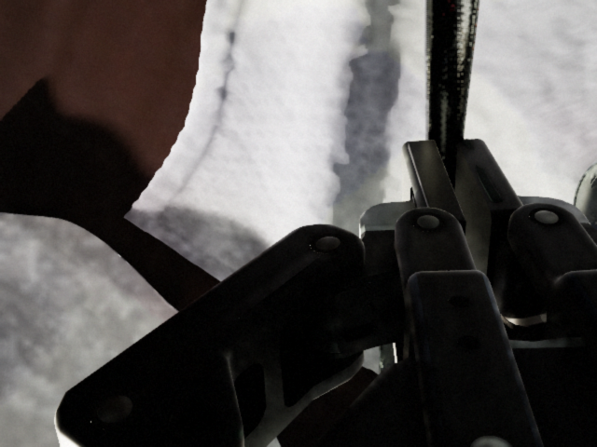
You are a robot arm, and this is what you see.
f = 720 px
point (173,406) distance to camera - 8.9 centimeters
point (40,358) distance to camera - 27.3 centimeters
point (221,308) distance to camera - 10.6 centimeters
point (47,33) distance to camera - 21.8 centimeters
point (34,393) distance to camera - 27.8 centimeters
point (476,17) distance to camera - 15.0 centimeters
